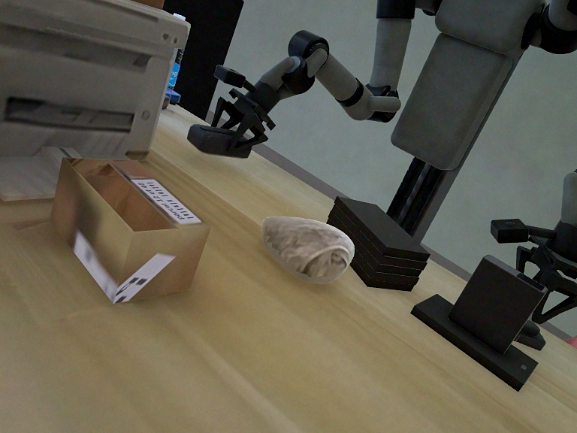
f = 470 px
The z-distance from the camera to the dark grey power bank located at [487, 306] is 64.0 centimeters.
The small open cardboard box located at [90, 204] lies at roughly 48.6 centimeters from the camera.
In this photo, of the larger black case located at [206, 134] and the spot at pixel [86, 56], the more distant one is the larger black case located at [206, 134].
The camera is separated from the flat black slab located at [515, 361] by 63.8 centimeters.
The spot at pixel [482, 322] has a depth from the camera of 64.6 centimeters.
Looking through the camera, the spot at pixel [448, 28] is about 105.6 centimeters away.
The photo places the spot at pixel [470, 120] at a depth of 107.0 centimeters.
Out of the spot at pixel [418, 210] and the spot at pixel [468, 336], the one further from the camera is the spot at pixel [418, 210].
